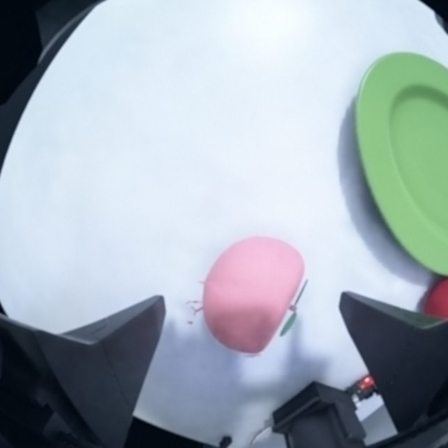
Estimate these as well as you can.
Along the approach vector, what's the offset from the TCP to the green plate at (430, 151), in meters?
0.04 meters

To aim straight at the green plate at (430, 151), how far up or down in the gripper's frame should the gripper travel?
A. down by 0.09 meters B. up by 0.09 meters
B.

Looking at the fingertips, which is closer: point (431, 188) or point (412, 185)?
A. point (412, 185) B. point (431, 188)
A.

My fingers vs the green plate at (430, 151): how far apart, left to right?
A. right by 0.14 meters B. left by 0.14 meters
A.

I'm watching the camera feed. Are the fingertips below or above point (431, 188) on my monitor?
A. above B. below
B.

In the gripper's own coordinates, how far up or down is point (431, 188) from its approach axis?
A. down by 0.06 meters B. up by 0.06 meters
B.

